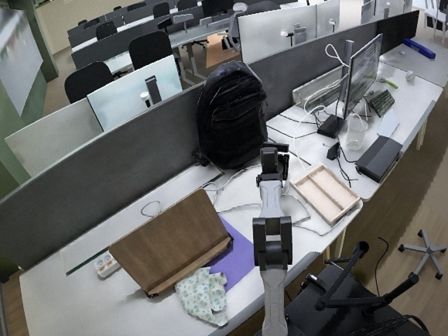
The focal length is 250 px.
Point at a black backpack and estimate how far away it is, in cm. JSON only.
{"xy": [226, 118], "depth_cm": 106.8}
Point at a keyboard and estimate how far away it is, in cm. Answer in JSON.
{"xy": [383, 100], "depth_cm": 153.8}
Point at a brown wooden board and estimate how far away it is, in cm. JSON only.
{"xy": [177, 235], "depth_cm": 80.3}
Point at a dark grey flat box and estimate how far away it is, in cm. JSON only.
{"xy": [374, 160], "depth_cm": 109.7}
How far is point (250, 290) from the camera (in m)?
0.78
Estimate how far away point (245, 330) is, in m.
1.21
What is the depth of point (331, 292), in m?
0.56
